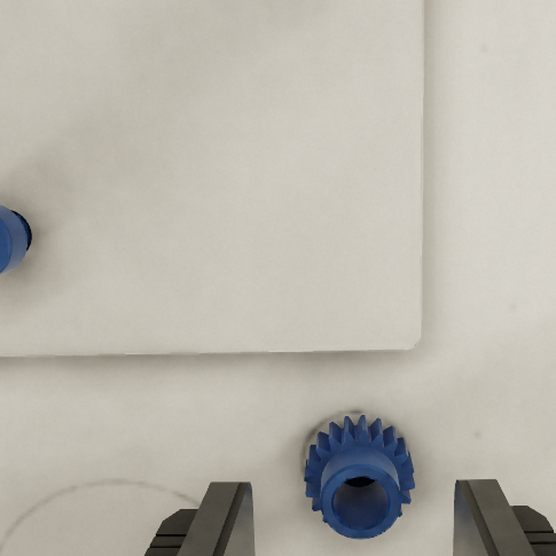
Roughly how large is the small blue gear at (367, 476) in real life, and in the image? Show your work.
Actual size ≈ 2.2 cm
Edge pixels: (306, 482), (413, 473)
Size in the image = sqrt((413 - 306)^2 + (482 - 473)^2) = 107 px
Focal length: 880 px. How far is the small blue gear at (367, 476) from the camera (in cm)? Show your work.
Distance from the camera = focal length * actual size / size in the image = 880 * 2.2 / 107 = 18.1 cm
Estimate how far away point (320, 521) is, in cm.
19.0
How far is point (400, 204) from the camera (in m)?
0.158
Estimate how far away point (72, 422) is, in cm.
18.3
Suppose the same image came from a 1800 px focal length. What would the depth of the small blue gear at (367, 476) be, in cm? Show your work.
Distance from the camera = focal length * actual size / size in the image = 1800 * 2.2 / 107 = 37.0 cm
